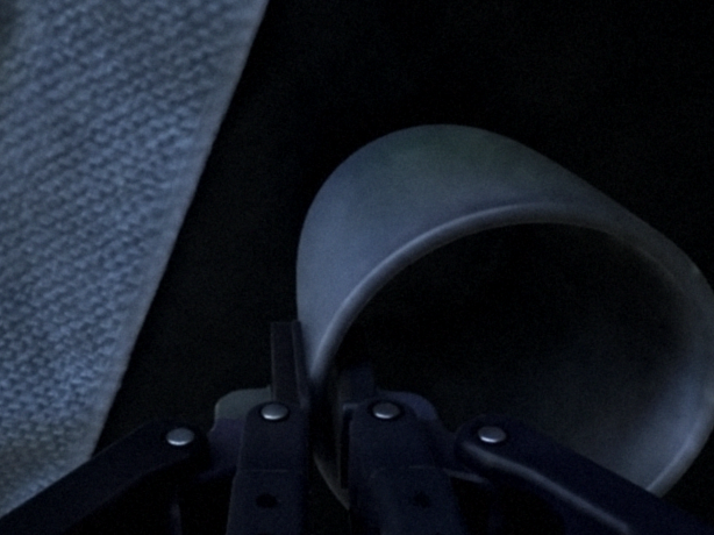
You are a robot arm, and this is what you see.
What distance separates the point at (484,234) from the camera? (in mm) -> 281 millimetres
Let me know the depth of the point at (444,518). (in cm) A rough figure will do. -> 13 centimetres
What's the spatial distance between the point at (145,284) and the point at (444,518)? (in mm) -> 178 millimetres
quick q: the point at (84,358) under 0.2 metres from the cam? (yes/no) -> no
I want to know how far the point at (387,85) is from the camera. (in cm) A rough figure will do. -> 27 centimetres
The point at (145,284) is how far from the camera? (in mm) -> 283 millimetres
